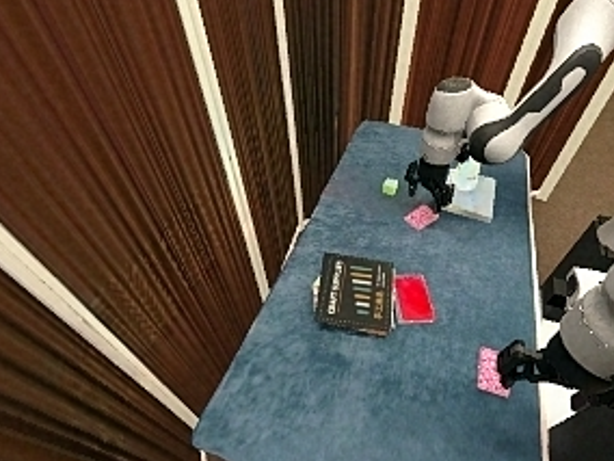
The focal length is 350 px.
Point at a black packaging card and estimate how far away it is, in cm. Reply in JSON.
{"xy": [340, 301], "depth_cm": 78.6}
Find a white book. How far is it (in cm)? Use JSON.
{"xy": [468, 204], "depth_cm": 101.9}
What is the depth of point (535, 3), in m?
1.31
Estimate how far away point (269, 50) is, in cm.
116.1
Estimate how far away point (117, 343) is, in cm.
76.8
